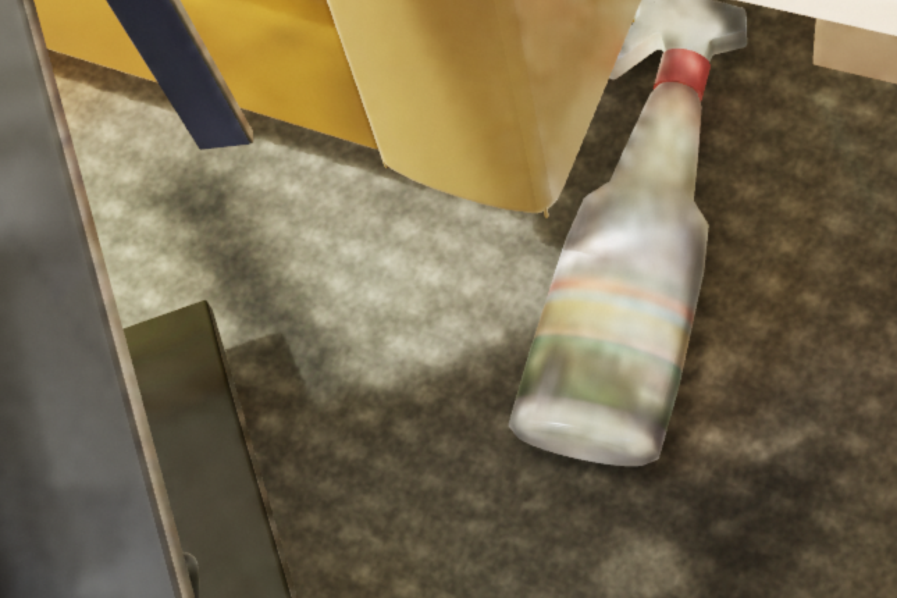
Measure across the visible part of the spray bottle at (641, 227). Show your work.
True size ≈ 8.1 cm
Edge pixels: (578, 210), (706, 246)
Size in pixels = sqrt((706 - 578)^2 + (246 - 210)^2) = 133 px
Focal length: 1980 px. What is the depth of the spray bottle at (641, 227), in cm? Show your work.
Distance from the camera = focal length * true size / size in pixels = 1980 * 8.1 / 133 = 120.6 cm
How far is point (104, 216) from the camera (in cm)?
129.5
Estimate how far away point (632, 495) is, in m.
1.18
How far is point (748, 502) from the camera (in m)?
1.17
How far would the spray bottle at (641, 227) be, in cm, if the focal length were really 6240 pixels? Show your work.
Distance from the camera = focal length * true size / size in pixels = 6240 * 8.1 / 133 = 380.0 cm
